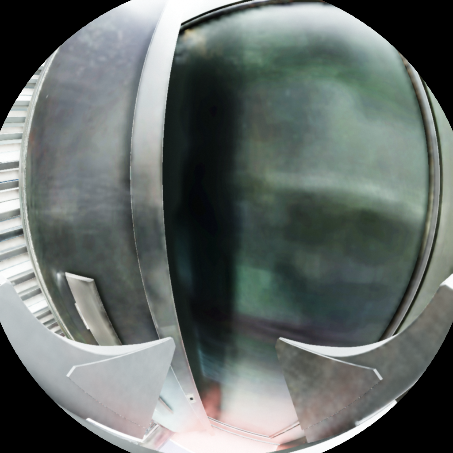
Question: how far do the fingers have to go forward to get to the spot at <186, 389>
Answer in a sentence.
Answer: The forward distance from the fingertips along the gripper's pointing direction to the spot at <186, 389> is 18 mm.

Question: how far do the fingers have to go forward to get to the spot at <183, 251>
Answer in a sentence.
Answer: The forward distance from the fingertips along the gripper's pointing direction to the spot at <183, 251> is 106 mm.

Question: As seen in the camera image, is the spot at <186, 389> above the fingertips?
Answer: No.

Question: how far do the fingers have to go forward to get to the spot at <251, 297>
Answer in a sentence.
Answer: The forward distance from the fingertips along the gripper's pointing direction to the spot at <251, 297> is 68 mm.

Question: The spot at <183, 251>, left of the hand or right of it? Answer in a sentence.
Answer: Measured against the claw, the spot at <183, 251> lies left.

